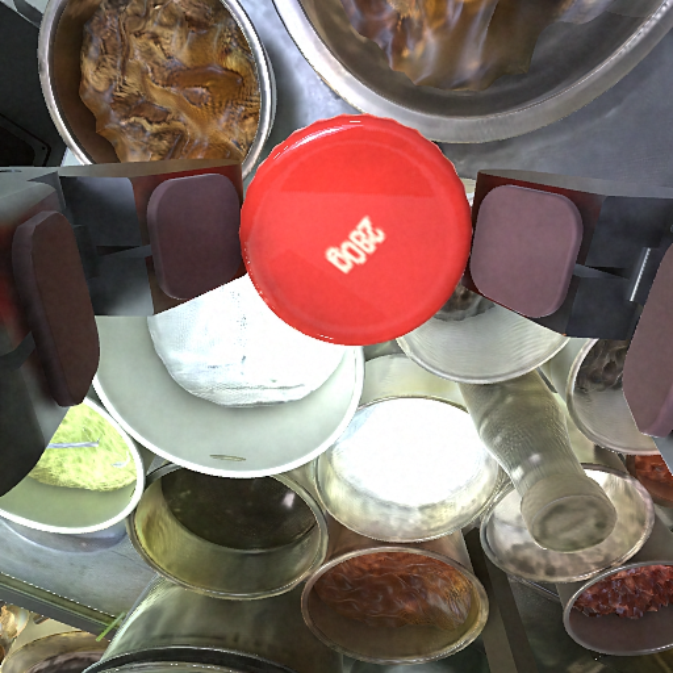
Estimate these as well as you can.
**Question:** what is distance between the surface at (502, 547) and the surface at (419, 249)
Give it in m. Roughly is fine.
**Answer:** 0.38 meters

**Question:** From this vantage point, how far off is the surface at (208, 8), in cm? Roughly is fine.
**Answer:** 27 centimeters

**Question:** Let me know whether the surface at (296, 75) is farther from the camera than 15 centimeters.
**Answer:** yes

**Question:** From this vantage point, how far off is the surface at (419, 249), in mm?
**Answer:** 126 millimeters

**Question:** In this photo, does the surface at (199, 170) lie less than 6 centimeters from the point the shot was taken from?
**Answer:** no

